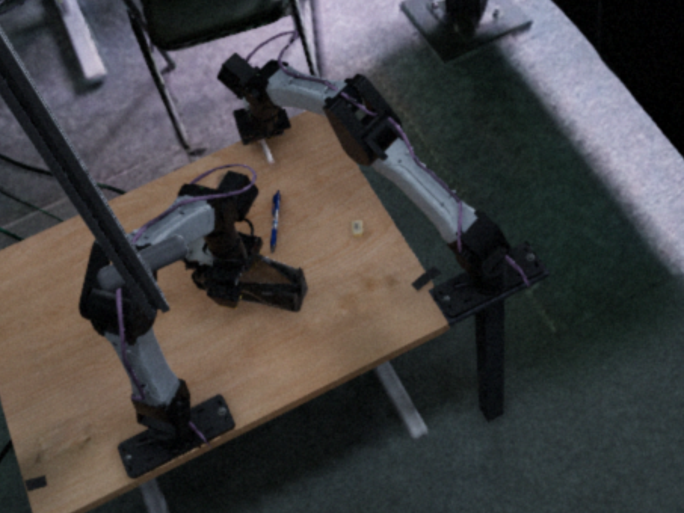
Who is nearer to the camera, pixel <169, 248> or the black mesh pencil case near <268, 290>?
pixel <169, 248>

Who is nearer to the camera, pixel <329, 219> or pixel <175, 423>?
pixel <175, 423>

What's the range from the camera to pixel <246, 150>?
1.97m

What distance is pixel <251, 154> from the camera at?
1.96m

